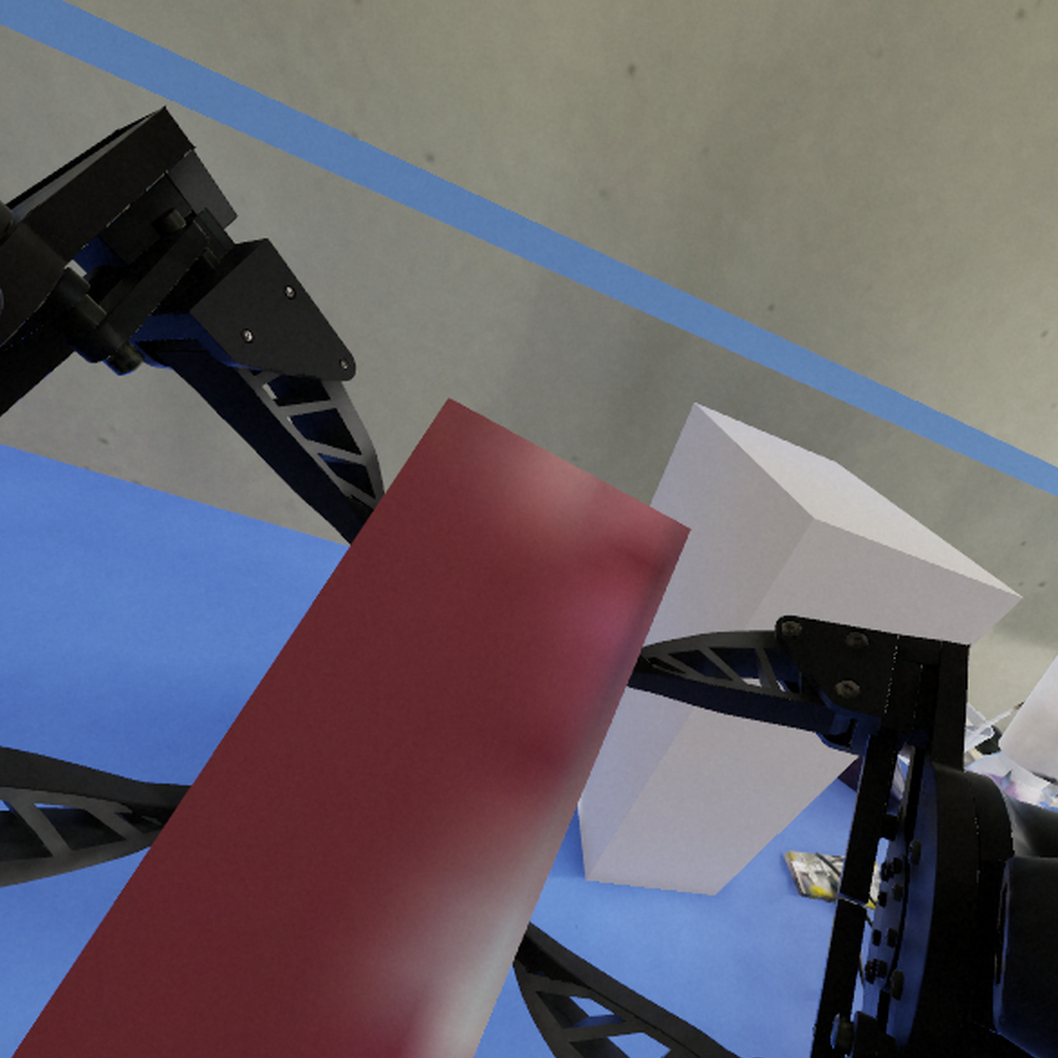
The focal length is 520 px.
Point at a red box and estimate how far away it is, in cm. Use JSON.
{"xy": [374, 748], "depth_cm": 13.2}
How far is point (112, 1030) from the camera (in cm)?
10.8
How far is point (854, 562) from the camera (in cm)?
22.6
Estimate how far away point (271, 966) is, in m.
0.12
